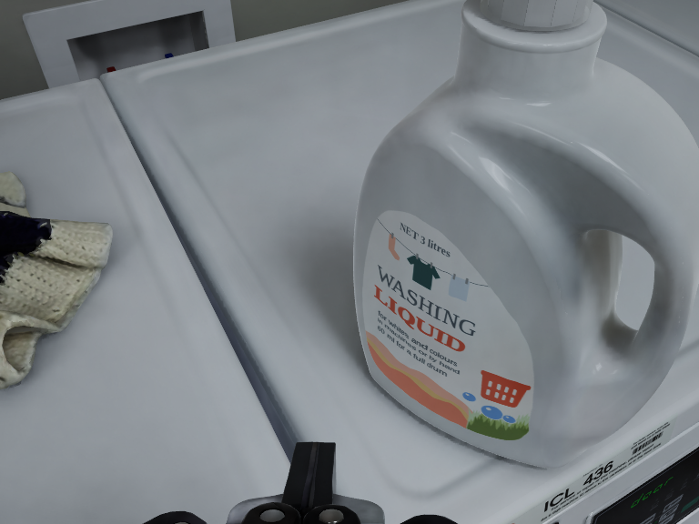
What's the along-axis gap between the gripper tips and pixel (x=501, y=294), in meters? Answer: 0.136m
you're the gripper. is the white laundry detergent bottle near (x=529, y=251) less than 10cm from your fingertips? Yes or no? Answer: no
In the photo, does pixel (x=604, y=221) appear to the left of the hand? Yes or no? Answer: no
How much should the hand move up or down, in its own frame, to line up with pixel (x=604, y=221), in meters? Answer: 0.064m up
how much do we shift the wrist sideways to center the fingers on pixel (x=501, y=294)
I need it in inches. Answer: 3.3in right
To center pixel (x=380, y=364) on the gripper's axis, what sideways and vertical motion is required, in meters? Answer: 0.031m right; 0.043m down
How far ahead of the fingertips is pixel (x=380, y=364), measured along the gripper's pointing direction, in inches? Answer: 9.5in
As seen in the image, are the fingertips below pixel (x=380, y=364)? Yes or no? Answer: yes
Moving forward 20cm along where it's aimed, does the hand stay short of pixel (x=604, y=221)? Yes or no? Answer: no
